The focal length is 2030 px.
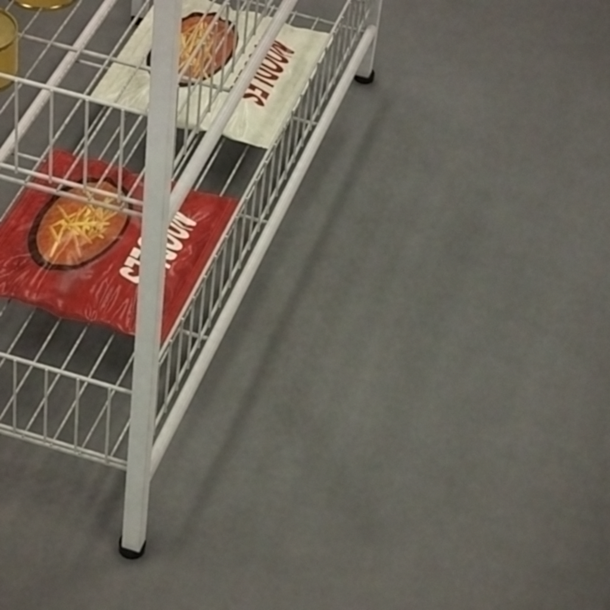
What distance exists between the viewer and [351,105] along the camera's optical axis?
81.01 inches

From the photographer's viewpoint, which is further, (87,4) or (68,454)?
(87,4)

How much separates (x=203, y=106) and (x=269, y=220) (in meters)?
0.148

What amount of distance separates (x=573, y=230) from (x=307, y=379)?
34.2cm

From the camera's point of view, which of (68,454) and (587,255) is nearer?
(68,454)

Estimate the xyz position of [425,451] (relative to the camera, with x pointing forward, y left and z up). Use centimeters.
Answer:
(170.7, -10.2, -12.4)

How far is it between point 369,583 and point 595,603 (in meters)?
0.180

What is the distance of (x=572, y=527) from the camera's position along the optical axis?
165.9cm

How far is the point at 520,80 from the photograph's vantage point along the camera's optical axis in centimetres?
211.6

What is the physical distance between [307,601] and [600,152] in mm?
669

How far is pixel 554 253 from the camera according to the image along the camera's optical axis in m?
1.914

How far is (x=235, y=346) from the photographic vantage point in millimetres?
1780

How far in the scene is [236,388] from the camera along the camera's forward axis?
1.742 m

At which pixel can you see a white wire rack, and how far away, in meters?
(166, 112), 1.297 meters

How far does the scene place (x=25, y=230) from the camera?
1.726 metres

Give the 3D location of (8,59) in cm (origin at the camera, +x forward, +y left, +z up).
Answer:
(147.6, 21.6, 17.8)

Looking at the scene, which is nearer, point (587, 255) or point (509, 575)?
point (509, 575)

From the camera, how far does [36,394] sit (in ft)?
5.625
